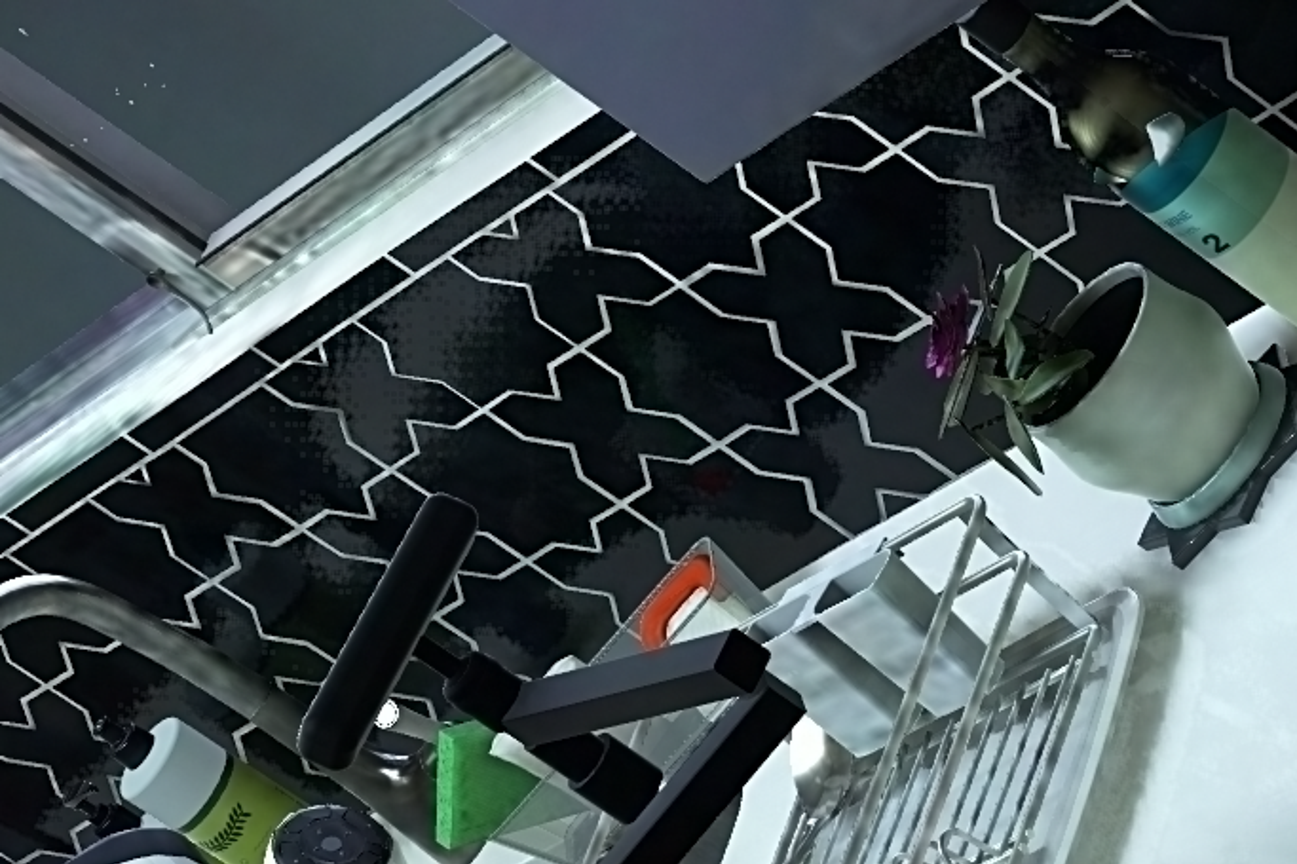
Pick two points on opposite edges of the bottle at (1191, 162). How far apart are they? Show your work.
True size ~ 7.3 cm
Edges: (1150, 218), (1232, 107)
Apparent size = sqrt((1232 - 1150)**2 + (218 - 107)**2) = 138 px
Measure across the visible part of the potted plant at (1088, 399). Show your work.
True size ~ 11.8 cm
Edges: (1080, 478), (1101, 275)
Apparent size = sqrt((1101 - 1080)**2 + (478 - 275)**2) = 204 px
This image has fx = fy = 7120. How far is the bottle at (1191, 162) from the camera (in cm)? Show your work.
Depth = focal length * true size / apparent size = 7120 * 7.3 / 138 = 376.6 cm
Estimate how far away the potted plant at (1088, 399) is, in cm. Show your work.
Depth = focal length * true size / apparent size = 7120 * 11.8 / 204 = 411.8 cm
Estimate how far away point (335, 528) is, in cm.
444.9
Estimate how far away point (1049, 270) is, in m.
4.031
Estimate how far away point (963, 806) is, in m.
3.935
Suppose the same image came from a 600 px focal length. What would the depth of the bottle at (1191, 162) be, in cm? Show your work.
Depth = focal length * true size / apparent size = 600 * 7.3 / 138 = 31.7 cm
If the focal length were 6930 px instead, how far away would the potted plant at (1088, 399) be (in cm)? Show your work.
Depth = focal length * true size / apparent size = 6930 * 11.8 / 204 = 400.9 cm
